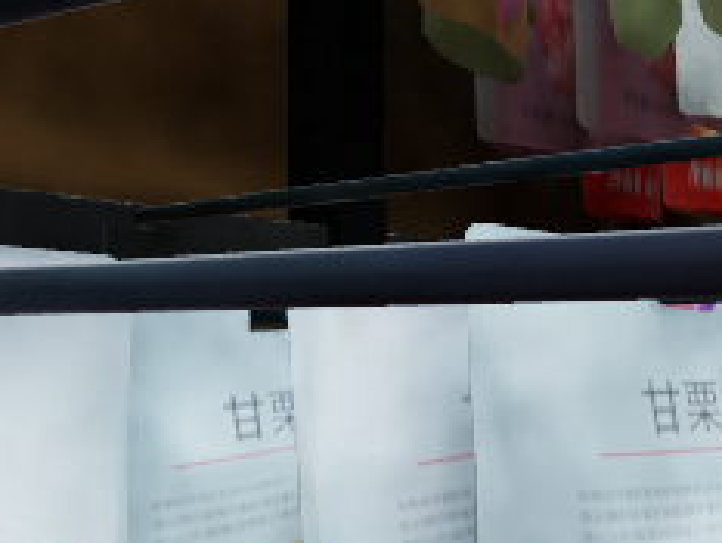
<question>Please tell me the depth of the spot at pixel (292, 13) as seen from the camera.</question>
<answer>around 14.5 inches</answer>
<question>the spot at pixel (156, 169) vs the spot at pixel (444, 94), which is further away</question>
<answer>the spot at pixel (444, 94)</answer>
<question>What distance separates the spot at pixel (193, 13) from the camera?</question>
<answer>around 13.0 inches</answer>
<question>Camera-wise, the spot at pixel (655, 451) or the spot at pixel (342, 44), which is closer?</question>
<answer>the spot at pixel (655, 451)</answer>
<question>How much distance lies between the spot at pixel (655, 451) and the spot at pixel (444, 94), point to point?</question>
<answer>around 13.3 inches</answer>
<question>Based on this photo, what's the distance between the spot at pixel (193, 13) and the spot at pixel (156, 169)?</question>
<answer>around 2.5 inches</answer>
